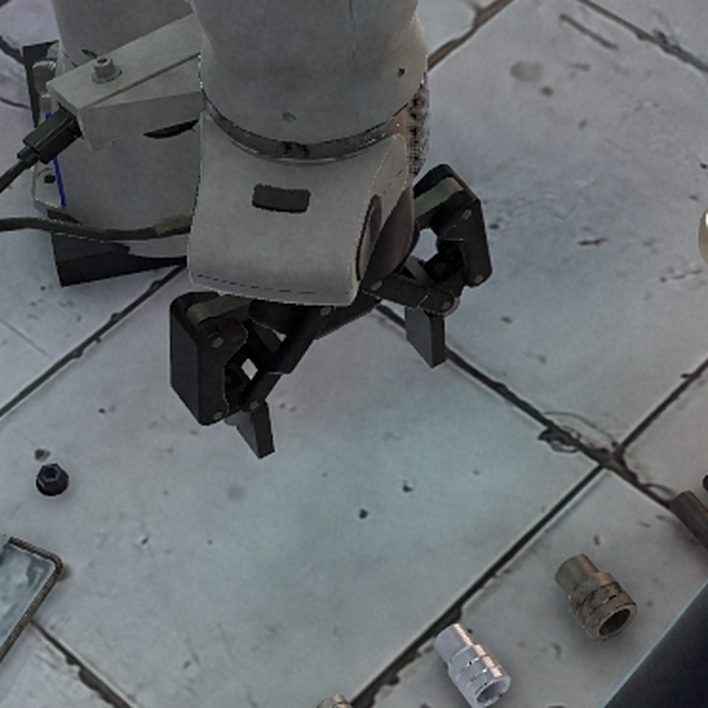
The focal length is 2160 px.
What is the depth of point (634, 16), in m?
1.519
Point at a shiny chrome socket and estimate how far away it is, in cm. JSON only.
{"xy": [460, 657], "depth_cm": 117.2}
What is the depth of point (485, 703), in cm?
117.6
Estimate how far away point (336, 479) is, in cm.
128.4
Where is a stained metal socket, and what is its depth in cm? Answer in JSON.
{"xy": [577, 575], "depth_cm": 119.8}
